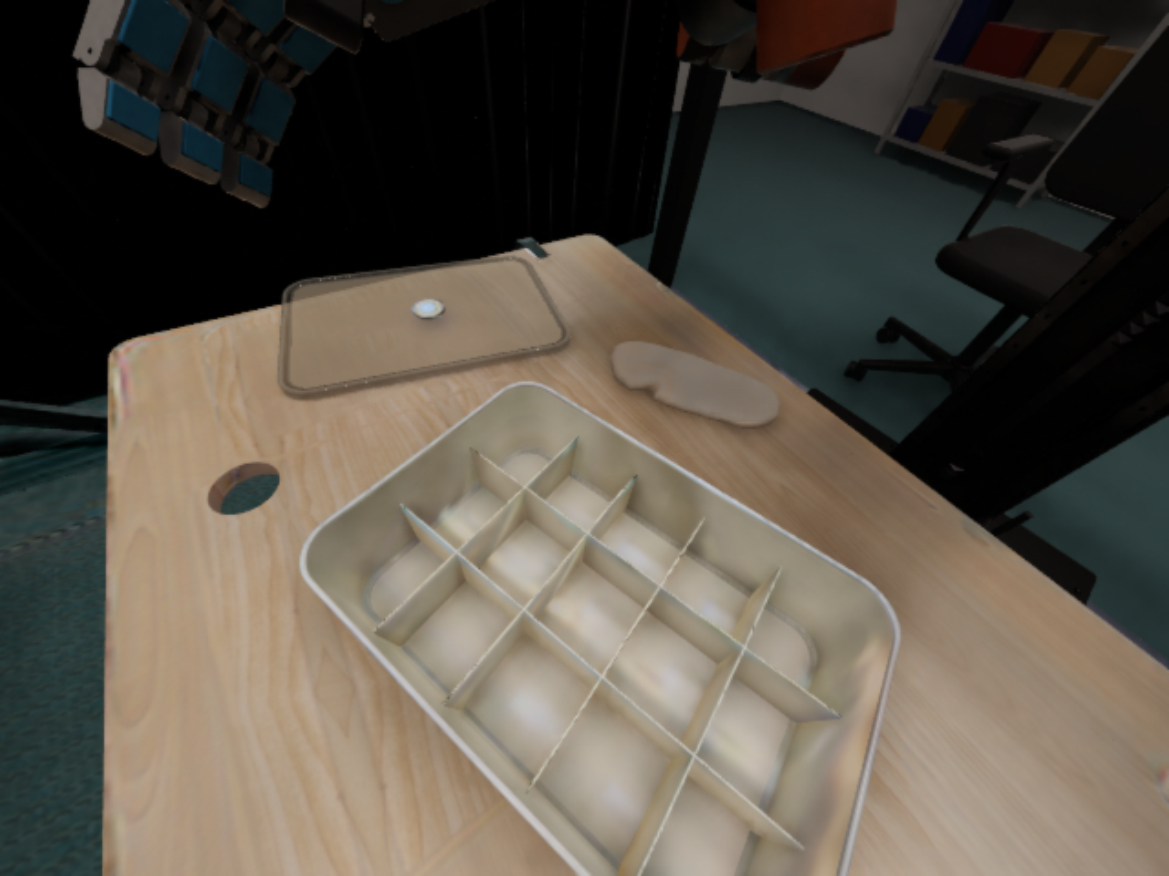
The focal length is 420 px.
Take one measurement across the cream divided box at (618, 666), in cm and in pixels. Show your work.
Actual size ≈ 20.8 cm
Edge pixels: (493, 784), (772, 523)
Apparent size = sqrt((772 - 493)^2 + (784 - 523)^2) = 382 px
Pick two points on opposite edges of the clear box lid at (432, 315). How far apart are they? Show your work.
Actual size ≈ 30.3 cm
Edge pixels: (279, 345), (549, 293)
Apparent size = sqrt((549 - 279)^2 + (345 - 293)^2) = 275 px
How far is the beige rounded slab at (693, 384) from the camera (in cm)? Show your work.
Actual size ≈ 18.3 cm
Edge pixels: (610, 357), (777, 412)
Apparent size = sqrt((777 - 610)^2 + (412 - 357)^2) = 176 px
Depth = focal length * actual size / apparent size = 420 * 18.3 / 176 = 43.7 cm
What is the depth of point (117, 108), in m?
0.226
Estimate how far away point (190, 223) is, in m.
1.080
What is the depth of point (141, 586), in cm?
28.9
